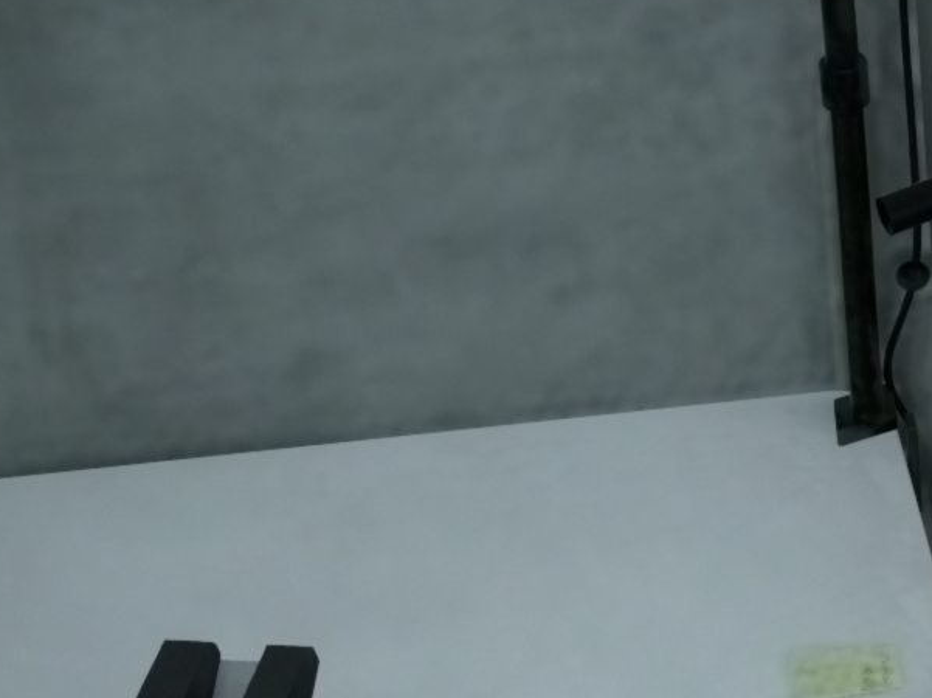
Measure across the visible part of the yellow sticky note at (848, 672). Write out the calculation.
Actual size ≈ 7.7 cm
Opposite edges: (791, 678), (899, 668)
Apparent size = √((899 - 791)² + (678 - 668)²) = 108 px
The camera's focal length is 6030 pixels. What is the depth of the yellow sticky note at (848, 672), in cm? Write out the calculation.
Depth = focal length · actual size / apparent size = 6030 · 7.7 / 108 = 429.9 cm
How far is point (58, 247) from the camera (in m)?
4.56
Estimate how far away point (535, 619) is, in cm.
438.2
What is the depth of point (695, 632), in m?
4.35
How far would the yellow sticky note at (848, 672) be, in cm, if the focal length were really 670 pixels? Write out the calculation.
Depth = focal length · actual size / apparent size = 670 · 7.7 / 108 = 47.8 cm
